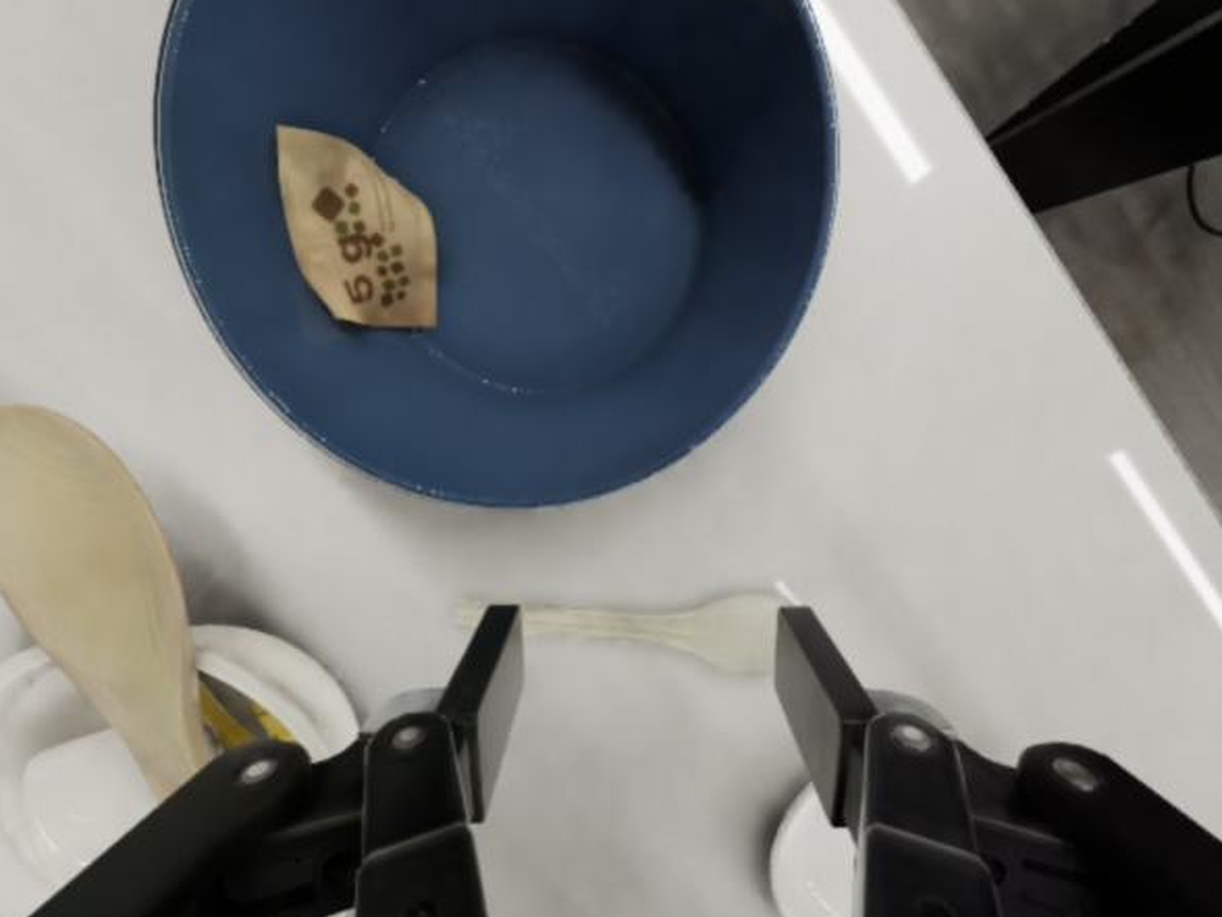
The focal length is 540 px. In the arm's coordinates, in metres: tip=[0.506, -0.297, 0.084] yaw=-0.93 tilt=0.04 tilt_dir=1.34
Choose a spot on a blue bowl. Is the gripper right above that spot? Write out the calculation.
Blue bowl: at (487, 19)
Spot straight below the gripper: (644, 510)
Gap right in the image ≈ -0.053 m
Gap up in the image ≈ 0.172 m
Image right, in the arm's axes = (cos(yaw), sin(yaw)) = (cos(-0.93), sin(-0.93)) = (0.598, -0.802)
Image up, in the arm's axes = (-sin(yaw), cos(yaw)) = (0.802, 0.598)
Move = gap right × image right + gap up × image up = -0.053 × (0.598, -0.802) + 0.172 × (0.802, 0.598) = (0.106, 0.145) m
Goal = tip + move = (0.506, -0.297) + (0.106, 0.145) = (0.612, -0.152) m
Length of the move = √(0.106² + 0.145²) = 0.180 m
Lined up (within 0.02 m)? 0.180 ≥ 0.02, so no
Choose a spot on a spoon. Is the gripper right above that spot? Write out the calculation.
Spoon: at (730, 633)
Spot straight below the gripper: (644, 510)
Gap right in the image ≈ 0.036 m
Gap up in the image ≈ -0.051 m
Image right, in the arm's axes = (cos(yaw), sin(yaw)) = (cos(-0.93), sin(-0.93)) = (0.598, -0.802)
Image up, in the arm's axes = (-sin(yaw), cos(yaw)) = (0.802, 0.598)
Move = gap right × image right + gap up × image up = 0.036 × (0.598, -0.802) + (-0.051) × (0.802, 0.598) = (-0.019, -0.059) m
Goal = tip + move = (0.506, -0.297) + (-0.019, -0.059) = (0.487, -0.356) m
Length of the move = √((-0.019)² + (-0.059)²) = 0.062 m
Lined up (within 0.02 m)? 0.062 ≥ 0.02, so no
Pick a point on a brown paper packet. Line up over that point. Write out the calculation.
Brown paper packet: at (391, 231)
Spot straight below the gripper: (644, 510)
Gap right in the image ≈ -0.086 m
Gap up in the image ≈ 0.104 m
Image right, in the arm's axes = (cos(yaw), sin(yaw)) = (cos(-0.93), sin(-0.93)) = (0.598, -0.802)
Image up, in the arm's axes = (-sin(yaw), cos(yaw)) = (0.802, 0.598)
Move = gap right × image right + gap up × image up = -0.086 × (0.598, -0.802) + 0.104 × (0.802, 0.598) = (0.032, 0.131) m
Goal = tip + move = (0.506, -0.297) + (0.032, 0.131) = (0.538, -0.166) m
Length of the move = √(0.032² + 0.131²) = 0.135 m
Lined up to begin with (within 0.02 m)? 0.135 ≥ 0.02, so no
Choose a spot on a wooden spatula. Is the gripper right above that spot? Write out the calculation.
Wooden spatula: at (82, 539)
Spot straight below the gripper: (644, 510)
Gap right in the image ≈ -0.175 m
Gap up in the image ≈ 0.007 m (measured in the arm's xy plane; from this camera angle, the point appears below the landing spot)
Image right, in the arm's axes = (cos(yaw), sin(yaw)) = (cos(-0.93), sin(-0.93)) = (0.598, -0.802)
Image up, in the arm's axes = (-sin(yaw), cos(yaw)) = (0.802, 0.598)
Move = gap right × image right + gap up × image up = -0.175 × (0.598, -0.802) + 0.007 × (0.802, 0.598) = (-0.099, 0.145) m
Goal = tip + move = (0.506, -0.297) + (-0.099, 0.145) = (0.407, -0.152) m
Length of the move = √((-0.099)² + 0.145²) = 0.176 m
Lined up (within 0.02 m)? 0.176 ≥ 0.02, so no
